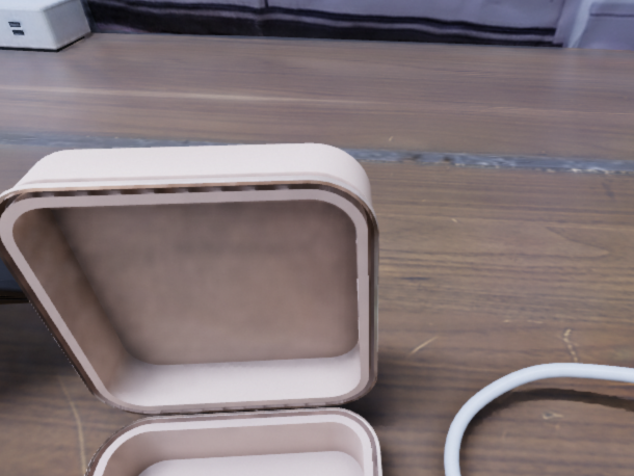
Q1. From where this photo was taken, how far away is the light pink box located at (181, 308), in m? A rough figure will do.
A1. 0.17 m.

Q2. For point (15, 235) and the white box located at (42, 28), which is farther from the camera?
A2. The white box located at (42, 28).

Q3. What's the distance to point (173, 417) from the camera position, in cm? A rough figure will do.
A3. 18 cm.

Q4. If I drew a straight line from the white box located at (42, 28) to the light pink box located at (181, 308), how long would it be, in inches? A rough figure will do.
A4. 21 in.

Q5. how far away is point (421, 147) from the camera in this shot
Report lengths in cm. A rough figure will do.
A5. 38 cm.

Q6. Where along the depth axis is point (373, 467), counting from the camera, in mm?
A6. 161 mm.

